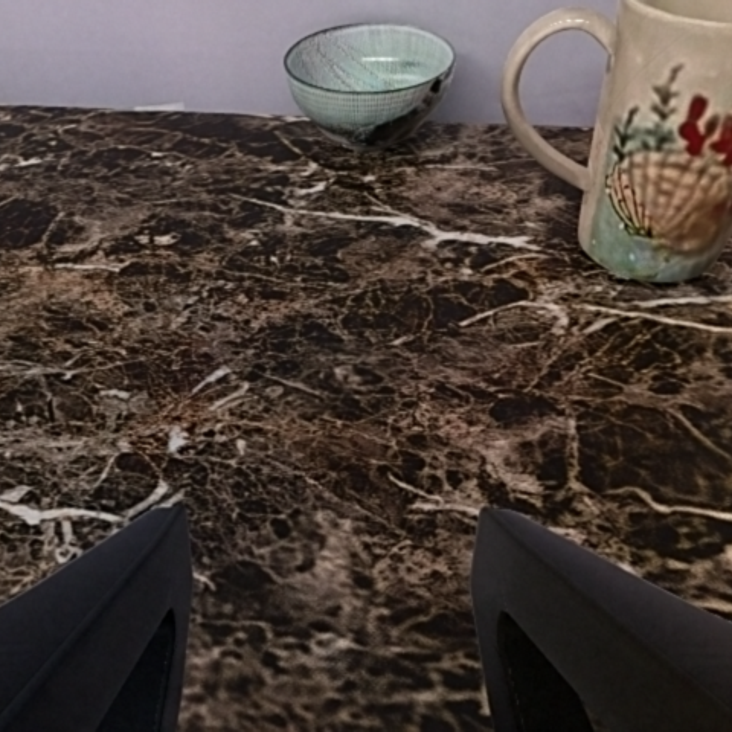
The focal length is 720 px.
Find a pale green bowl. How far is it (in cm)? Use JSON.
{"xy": [400, 67], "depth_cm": 53.4}
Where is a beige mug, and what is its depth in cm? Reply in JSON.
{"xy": [723, 127], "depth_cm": 32.0}
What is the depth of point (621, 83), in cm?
33.8
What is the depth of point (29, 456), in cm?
33.7
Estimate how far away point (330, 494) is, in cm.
31.1
